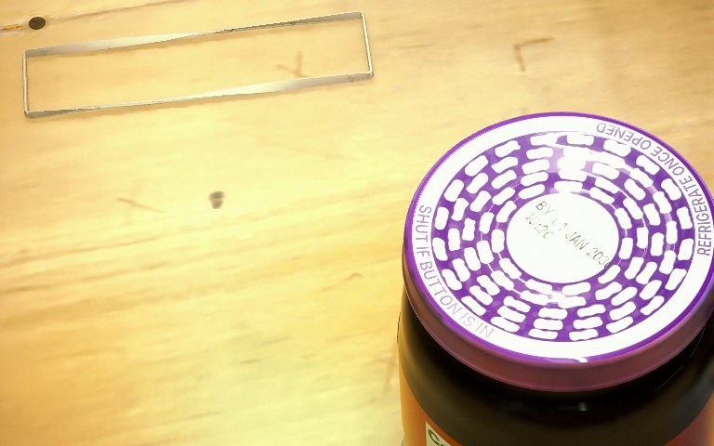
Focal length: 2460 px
Q1. What distance is pixel x=397, y=193 from the camera at?
A. 113.5 centimetres
B. 68.2 centimetres
C. 188.9 centimetres
A1. B. 68.2 centimetres

Q2. Would you say pixel x=410, y=435 lies more than 90 centimetres from where the camera is?
A. Yes
B. No
A2. B. No

Q3. What distance is pixel x=294, y=190 from the camera at?
A. 113.1 centimetres
B. 68.4 centimetres
A3. B. 68.4 centimetres

